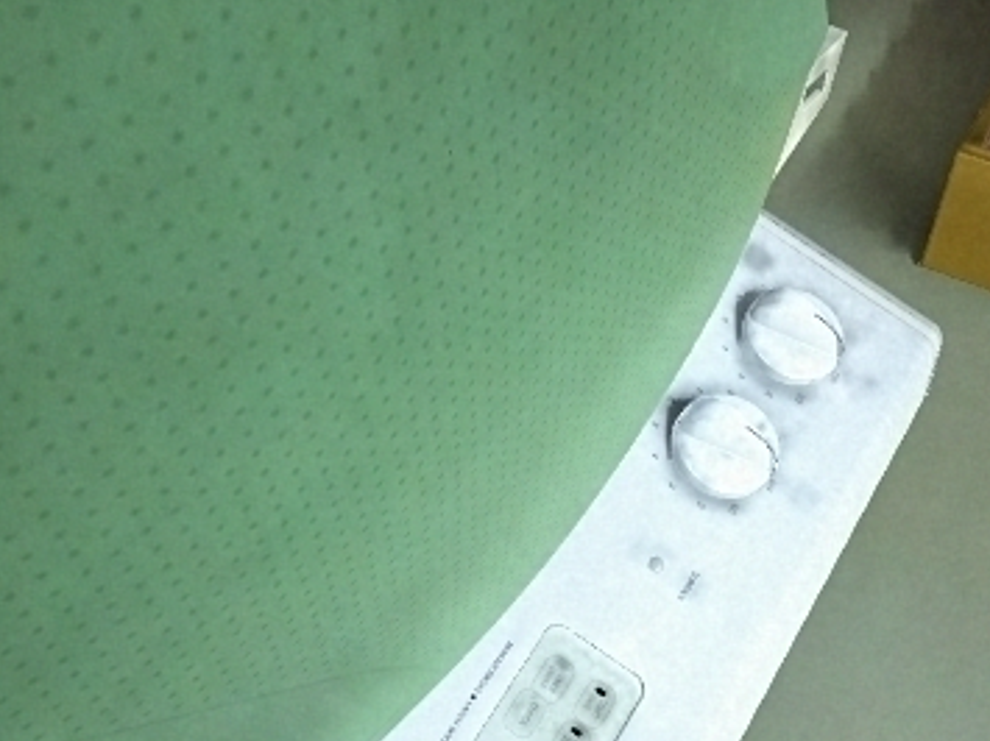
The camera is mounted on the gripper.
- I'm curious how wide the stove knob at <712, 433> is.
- about 5.1 cm
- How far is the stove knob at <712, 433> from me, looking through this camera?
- about 52.3 cm
